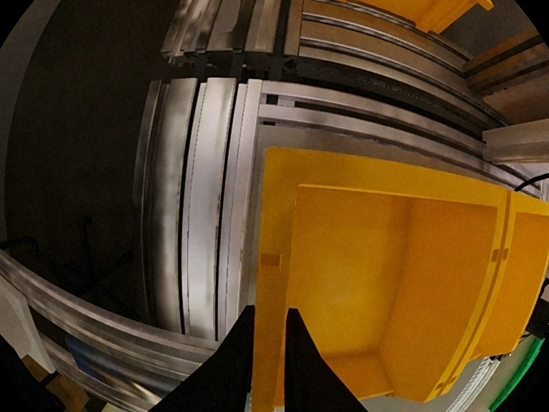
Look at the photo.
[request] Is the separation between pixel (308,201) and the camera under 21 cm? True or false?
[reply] True.
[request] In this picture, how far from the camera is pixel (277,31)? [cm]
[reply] Roughly 13.7 cm.
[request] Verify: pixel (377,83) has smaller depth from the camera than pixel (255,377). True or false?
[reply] False.
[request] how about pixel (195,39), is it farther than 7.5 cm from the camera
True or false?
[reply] True.
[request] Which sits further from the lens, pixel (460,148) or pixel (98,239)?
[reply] Pixel (98,239).
